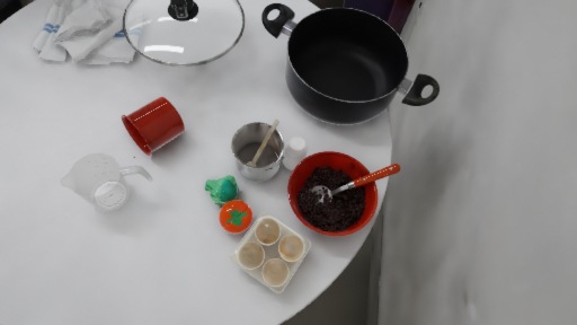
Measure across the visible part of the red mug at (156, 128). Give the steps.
True size ≈ 7.7 cm
Edge pixels: (141, 107), (167, 142)
Size in pixels = sqrt((167 - 141)^2 + (142 - 107)^2) = 44 px
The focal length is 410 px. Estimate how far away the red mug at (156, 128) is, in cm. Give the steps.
Depth = focal length * true size / size in pixels = 410 * 7.7 / 44 = 71.8 cm
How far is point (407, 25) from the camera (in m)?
1.636
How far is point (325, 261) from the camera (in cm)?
71.8
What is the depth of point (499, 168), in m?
0.724
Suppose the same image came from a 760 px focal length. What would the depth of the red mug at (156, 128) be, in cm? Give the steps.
Depth = focal length * true size / size in pixels = 760 * 7.7 / 44 = 133.0 cm
